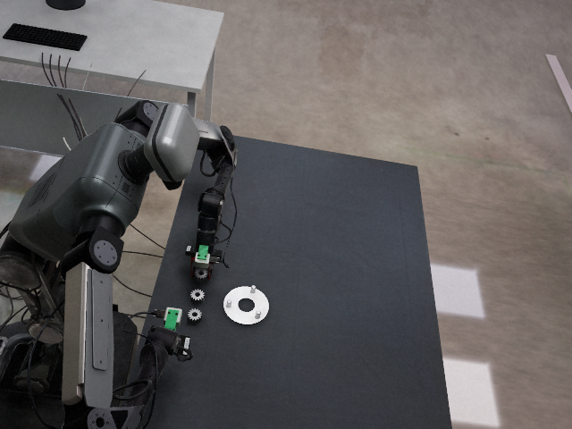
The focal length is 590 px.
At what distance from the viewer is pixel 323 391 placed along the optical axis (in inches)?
64.31

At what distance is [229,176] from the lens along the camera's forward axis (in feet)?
6.014

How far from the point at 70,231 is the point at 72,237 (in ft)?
0.058

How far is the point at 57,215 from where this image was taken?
133.8 cm

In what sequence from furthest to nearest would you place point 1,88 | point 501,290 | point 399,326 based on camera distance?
point 501,290 > point 1,88 > point 399,326

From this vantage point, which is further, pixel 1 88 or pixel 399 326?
pixel 1 88

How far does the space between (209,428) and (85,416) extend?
499 millimetres

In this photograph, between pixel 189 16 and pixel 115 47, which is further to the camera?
pixel 189 16

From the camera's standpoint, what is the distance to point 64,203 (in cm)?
133.4

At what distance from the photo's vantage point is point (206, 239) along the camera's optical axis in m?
1.749

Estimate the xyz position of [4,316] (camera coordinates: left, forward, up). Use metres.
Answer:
(1.264, 2.639, -0.459)

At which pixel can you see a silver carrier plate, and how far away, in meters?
(253, 319), 1.752 meters

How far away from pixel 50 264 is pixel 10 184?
1736 mm

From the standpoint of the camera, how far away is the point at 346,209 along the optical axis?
84.37 inches

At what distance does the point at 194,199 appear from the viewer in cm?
206.6

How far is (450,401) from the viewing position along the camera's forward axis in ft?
8.772

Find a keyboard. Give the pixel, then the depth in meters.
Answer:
(41, 37), 2.816 meters

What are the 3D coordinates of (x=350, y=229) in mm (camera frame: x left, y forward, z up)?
(-229, 2078, -52)

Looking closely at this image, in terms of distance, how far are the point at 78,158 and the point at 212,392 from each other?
0.704m
